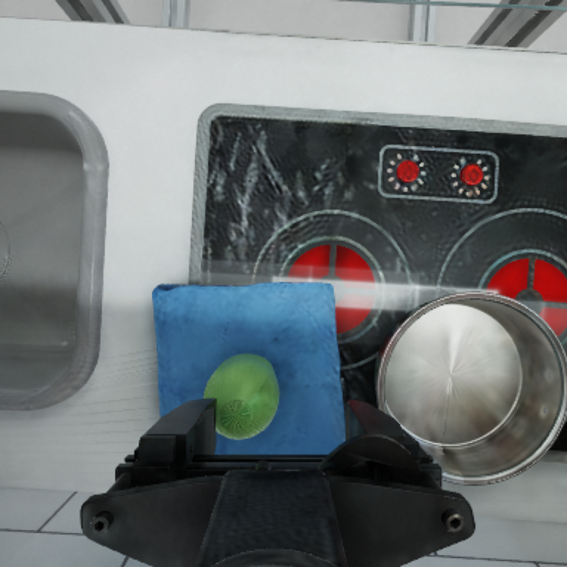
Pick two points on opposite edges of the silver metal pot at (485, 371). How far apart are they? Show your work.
True span ≈ 9.0 cm
Opposite edges: (478, 291), (541, 459)
Apparent span = √((541 - 478)² + (459 - 291)²) = 179 px
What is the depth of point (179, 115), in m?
0.226
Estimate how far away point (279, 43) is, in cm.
22.6
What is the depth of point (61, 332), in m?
0.280
